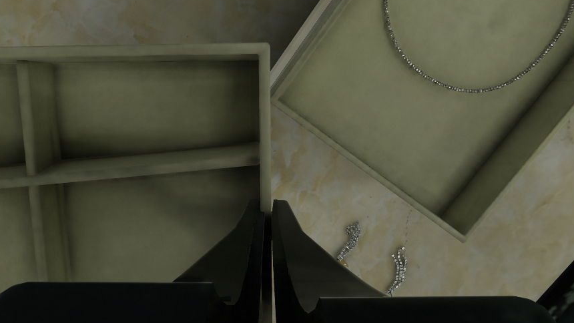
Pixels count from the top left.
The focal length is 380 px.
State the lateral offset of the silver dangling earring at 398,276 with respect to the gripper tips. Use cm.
right: 12.3
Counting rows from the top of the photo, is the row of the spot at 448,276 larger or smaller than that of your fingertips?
larger
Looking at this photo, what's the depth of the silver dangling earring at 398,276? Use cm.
35.3
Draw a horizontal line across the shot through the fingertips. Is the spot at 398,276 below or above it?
below
